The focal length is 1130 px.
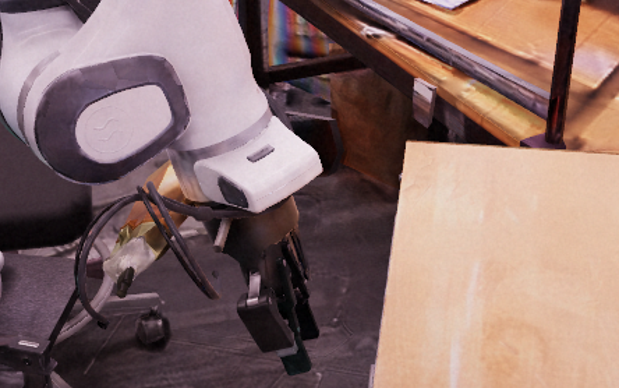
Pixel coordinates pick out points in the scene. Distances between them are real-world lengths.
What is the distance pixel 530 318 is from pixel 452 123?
803mm

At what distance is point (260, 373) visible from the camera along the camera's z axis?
2191 millimetres

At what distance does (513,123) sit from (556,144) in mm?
95

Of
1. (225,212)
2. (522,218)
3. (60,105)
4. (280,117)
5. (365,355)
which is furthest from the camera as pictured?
(365,355)

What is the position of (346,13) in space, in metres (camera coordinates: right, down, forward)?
(0.060, -0.294, 1.845)

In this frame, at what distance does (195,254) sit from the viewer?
8.394ft

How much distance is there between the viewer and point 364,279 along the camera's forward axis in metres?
2.473

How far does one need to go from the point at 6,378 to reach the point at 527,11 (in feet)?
3.816

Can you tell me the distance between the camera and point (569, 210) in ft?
3.268

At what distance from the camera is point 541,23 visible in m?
1.813

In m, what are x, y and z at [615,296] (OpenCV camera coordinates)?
(0.236, 0.079, 0.882)

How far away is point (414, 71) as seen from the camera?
1664 millimetres

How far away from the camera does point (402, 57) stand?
1.691m

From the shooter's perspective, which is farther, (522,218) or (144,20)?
(522,218)

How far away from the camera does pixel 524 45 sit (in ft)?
5.692

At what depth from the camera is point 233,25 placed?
2.710 feet

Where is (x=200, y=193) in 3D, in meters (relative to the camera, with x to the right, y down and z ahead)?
(-0.083, -0.001, 0.858)

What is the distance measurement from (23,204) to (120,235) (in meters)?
0.877

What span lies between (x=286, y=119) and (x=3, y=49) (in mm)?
227

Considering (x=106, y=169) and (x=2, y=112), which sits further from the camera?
(x=2, y=112)

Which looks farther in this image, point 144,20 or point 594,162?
point 594,162

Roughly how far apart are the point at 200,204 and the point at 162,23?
15.6 centimetres

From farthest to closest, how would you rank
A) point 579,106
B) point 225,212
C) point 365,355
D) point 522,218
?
point 365,355 > point 579,106 > point 522,218 > point 225,212
